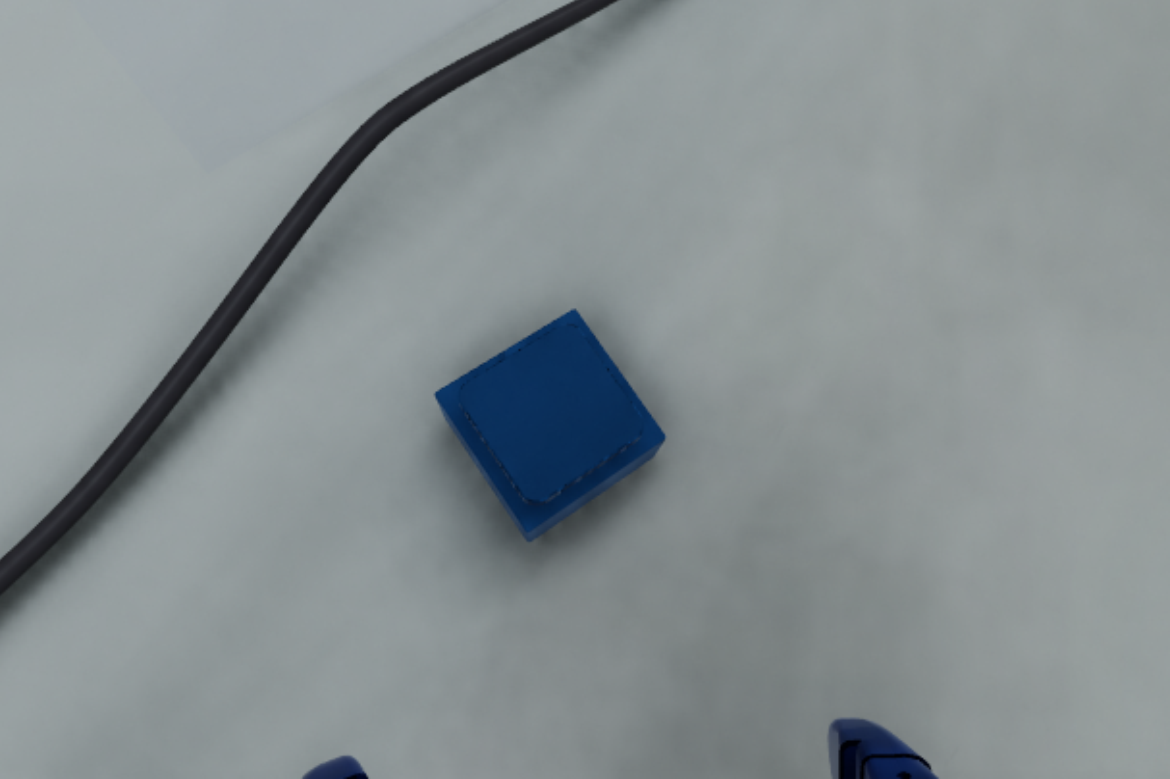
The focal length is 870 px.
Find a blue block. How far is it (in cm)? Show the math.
Location: (542, 419)
Edges: (478, 470), (622, 374)
Size in the image = sqrt((622 - 478)**2 + (470 - 374)**2) = 173 px
True size ~ 3.3 cm
Depth = focal length * true size / size in the image = 870 * 3.3 / 173 = 16.6 cm
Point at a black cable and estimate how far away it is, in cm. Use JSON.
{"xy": [64, 515], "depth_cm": 15.4}
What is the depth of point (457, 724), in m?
0.164
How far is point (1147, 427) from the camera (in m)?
0.207
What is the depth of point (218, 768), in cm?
15.6
